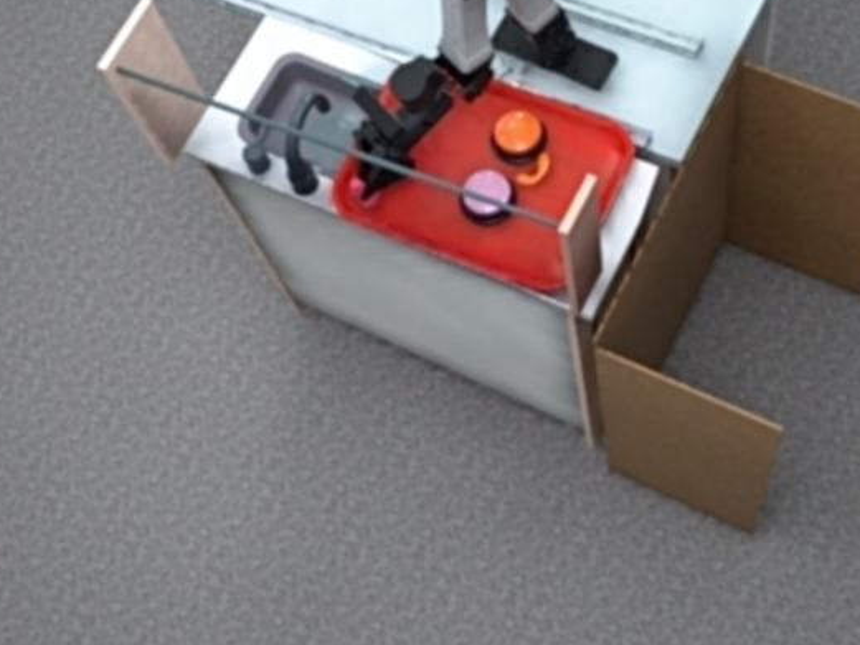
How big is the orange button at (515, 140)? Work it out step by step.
Physical span ≈ 8.4 cm
Opposite edges: (498, 158), (537, 119)
Span in pixels = √((537 − 498)² + (158 − 119)²) = 55 px
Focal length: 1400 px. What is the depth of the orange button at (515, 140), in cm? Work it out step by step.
Depth = focal length × physical span ÷ span in pixels = 1400 × 8.4 ÷ 55 = 213.8 cm
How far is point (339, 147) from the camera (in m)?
1.888
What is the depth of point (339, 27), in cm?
227.5
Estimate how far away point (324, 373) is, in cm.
286.5
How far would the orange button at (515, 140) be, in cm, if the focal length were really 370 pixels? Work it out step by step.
Depth = focal length × physical span ÷ span in pixels = 370 × 8.4 ÷ 55 = 56.5 cm
